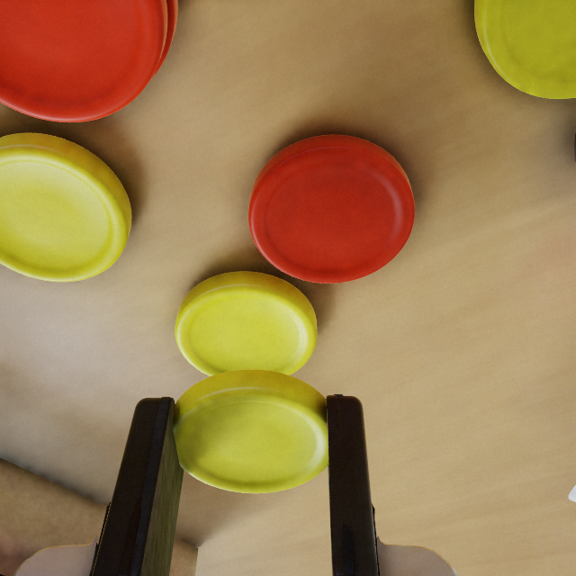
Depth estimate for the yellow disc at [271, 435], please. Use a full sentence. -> In camera coordinates, the yellow disc at [271, 435] has a depth of 119mm.
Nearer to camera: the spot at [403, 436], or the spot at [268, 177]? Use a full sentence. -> Looking at the spot at [403, 436] and the spot at [268, 177], what sits nearer the lens is the spot at [268, 177].
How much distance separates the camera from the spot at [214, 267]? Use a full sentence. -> The spot at [214, 267] lies at roughly 138mm from the camera.
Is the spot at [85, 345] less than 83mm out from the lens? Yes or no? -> no
